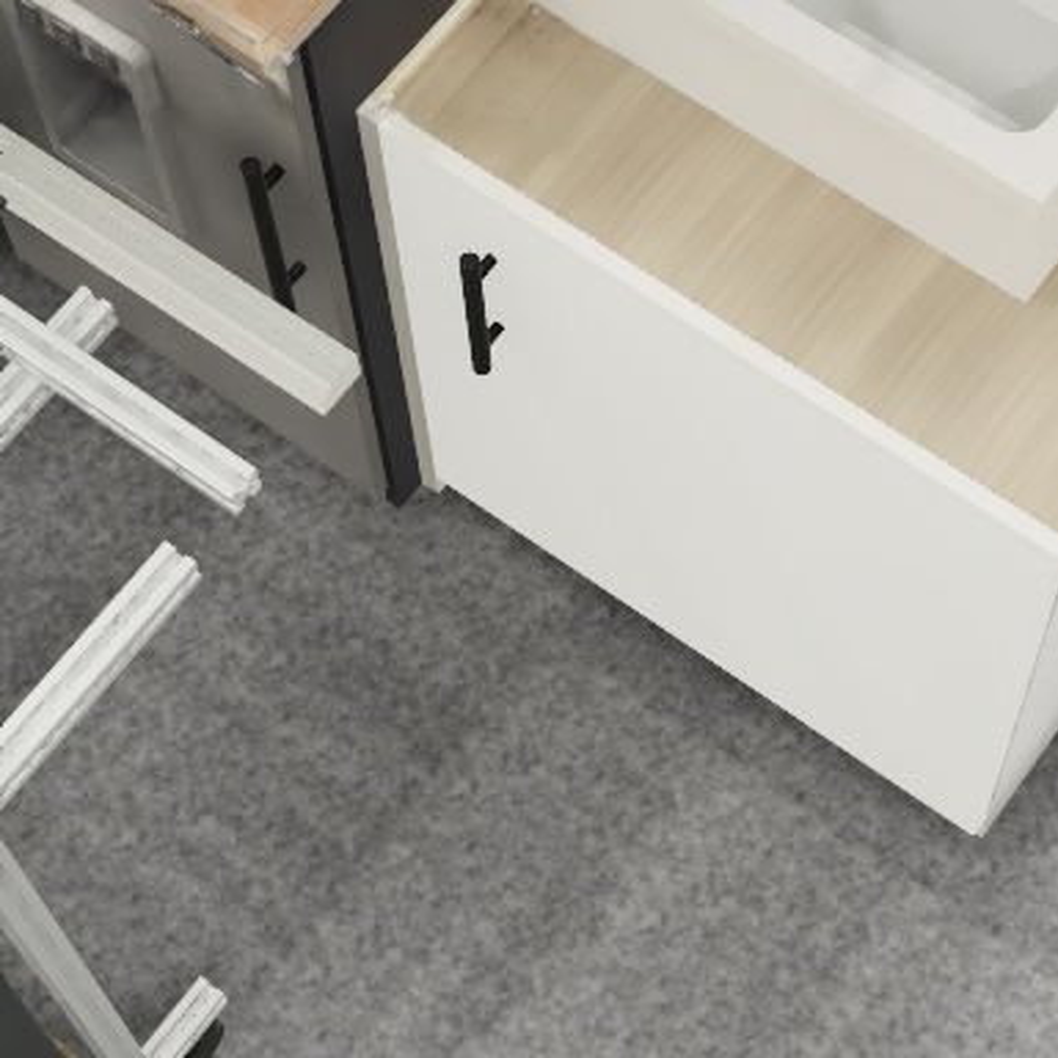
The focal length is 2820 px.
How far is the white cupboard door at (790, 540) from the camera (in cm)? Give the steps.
Actual span ≈ 45.6 cm
Endpoints: (405, 295), (1024, 689)
Span in pixels = sqrt((1024 - 405)^2 + (689 - 295)^2) = 734 px
Distance from the camera = focal length * actual span / span in pixels = 2820 * 45.6 / 734 = 175.2 cm
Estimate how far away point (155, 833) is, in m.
1.91
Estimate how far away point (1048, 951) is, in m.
1.88
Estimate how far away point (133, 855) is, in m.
1.90
